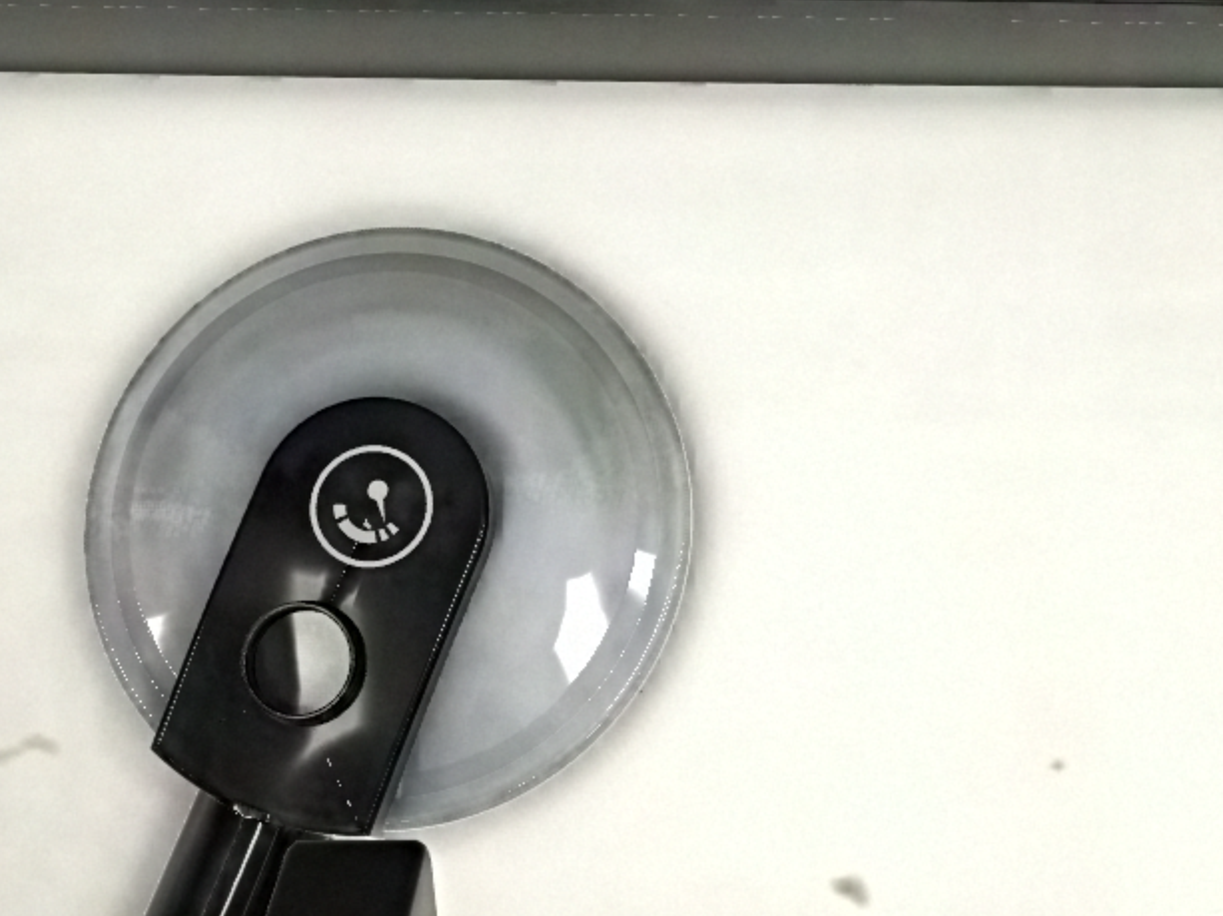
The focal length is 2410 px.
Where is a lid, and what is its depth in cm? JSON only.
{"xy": [433, 469], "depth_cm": 50.2}
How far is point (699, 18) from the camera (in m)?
0.507
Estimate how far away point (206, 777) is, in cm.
49.4
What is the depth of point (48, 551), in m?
0.523
